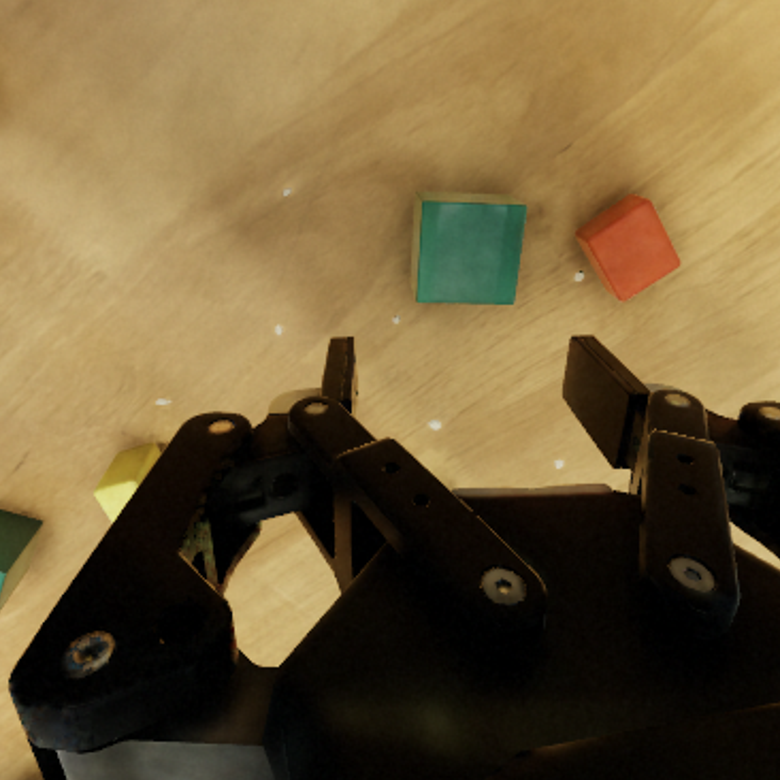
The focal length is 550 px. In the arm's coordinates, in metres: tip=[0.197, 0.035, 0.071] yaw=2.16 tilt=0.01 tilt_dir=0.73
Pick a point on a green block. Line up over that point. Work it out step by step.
Green block: pixel (476, 261)
Spot straight below the gripper: (431, 285)
Offset right in the picture ≈ 0.013 m
Offset up in the picture ≈ 0.019 m
Picture right, in the arm's axes = (cos(yaw), sin(yaw)) = (cos(2.16), sin(2.16)) = (-0.556, 0.831)
Picture up, in the arm's axes = (-sin(yaw), cos(yaw)) = (-0.831, -0.556)
Move = offset right * picture right + offset up * picture up = 0.013 * (-0.556, 0.831) + 0.019 * (-0.831, -0.556) = (-0.023, 0.000) m
Target = tip + move = (0.197, 0.035) + (-0.023, 0.000) = (0.174, 0.035) m
Length of the move = sqrt((-0.023)^2 + 0.000^2) = 0.023 m
Already lined up (within 0.02 m)? 0.023 >= 0.02, so no
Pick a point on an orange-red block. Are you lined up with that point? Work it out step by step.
Orange-red block: pixel (627, 254)
Spot straight below the gripper: (431, 285)
Offset right in the picture ≈ 0.075 m
Offset up in the picture ≈ 0.019 m
Picture right, in the arm's axes = (cos(yaw), sin(yaw)) = (cos(2.16), sin(2.16)) = (-0.556, 0.831)
Picture up, in the arm's axes = (-sin(yaw), cos(yaw)) = (-0.831, -0.556)
Move = offset right * picture right + offset up * picture up = 0.075 * (-0.556, 0.831) + 0.019 * (-0.831, -0.556) = (-0.057, 0.052) m
Target = tip + move = (0.197, 0.035) + (-0.057, 0.052) = (0.140, 0.087) m
Length of the move = sqrt((-0.057)^2 + 0.052^2) = 0.077 m
Lined up (within 0.02 m)? 0.077 >= 0.02, so no
